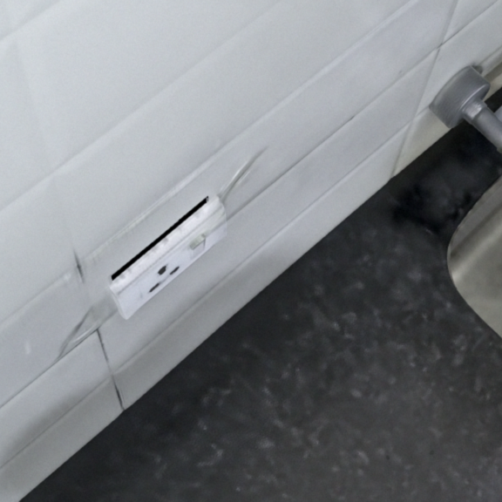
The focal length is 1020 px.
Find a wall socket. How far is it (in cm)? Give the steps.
Position in the image: (137, 282)
Edges: (116, 303), (225, 212)
Size in pixels = √((225 - 116)² + (303 - 212)²) = 142 px
Real size ≈ 12.3 cm
Depth = focal length · real size / size in pixels = 1020 · 12.3 / 142 = 88.4 cm
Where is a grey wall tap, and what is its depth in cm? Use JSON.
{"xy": [451, 113], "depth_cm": 118.2}
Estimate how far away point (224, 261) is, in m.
1.044
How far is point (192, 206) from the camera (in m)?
0.852
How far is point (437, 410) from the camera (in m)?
1.222
